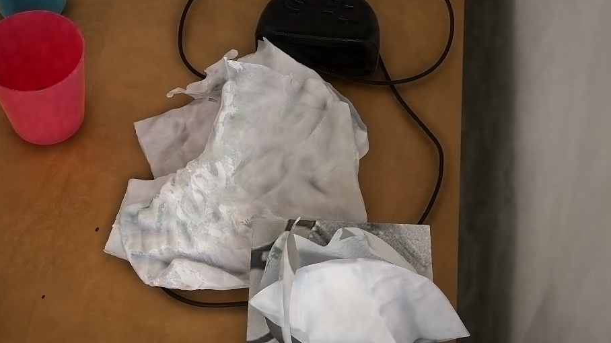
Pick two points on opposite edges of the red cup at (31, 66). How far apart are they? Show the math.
True size ≈ 10.2 cm
Edges: (31, 10), (31, 143)
Size in the image = 143 - 10 = 133 px
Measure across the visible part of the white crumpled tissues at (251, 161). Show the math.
True size ≈ 20.2 cm
Edges: (107, 240), (353, 106)
Size in the image = √((353 - 107)² + (240 - 106)²) = 280 px
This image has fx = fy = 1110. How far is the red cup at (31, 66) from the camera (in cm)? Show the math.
Distance = focal length × true size / size in the image = 1110 × 10.2 / 133 = 85.1 cm
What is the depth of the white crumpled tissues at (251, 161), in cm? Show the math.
Distance = focal length × true size / size in the image = 1110 × 20.2 / 280 = 80.1 cm
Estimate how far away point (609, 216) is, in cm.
54.9
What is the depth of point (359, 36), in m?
0.867
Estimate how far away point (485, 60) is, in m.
1.118
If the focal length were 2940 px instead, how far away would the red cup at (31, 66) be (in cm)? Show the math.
Distance = focal length × true size / size in the image = 2940 × 10.2 / 133 = 225.5 cm
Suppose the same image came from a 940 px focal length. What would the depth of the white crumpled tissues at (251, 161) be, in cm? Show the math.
Distance = focal length × true size / size in the image = 940 × 20.2 / 280 = 67.8 cm
